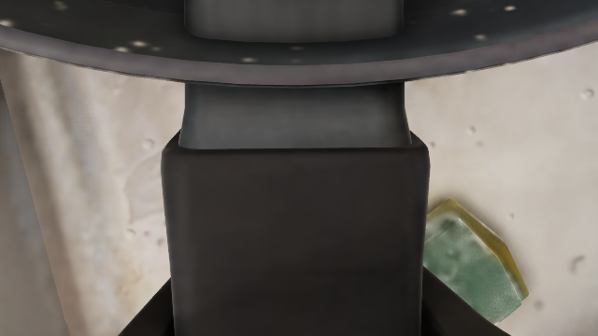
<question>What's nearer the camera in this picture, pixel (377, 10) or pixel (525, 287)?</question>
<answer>Pixel (377, 10).</answer>
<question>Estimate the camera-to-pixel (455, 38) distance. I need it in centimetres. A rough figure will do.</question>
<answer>About 8 cm.</answer>
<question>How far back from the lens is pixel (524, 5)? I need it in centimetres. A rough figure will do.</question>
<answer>About 8 cm.</answer>
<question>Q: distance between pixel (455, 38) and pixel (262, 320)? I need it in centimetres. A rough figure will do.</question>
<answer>About 5 cm.</answer>
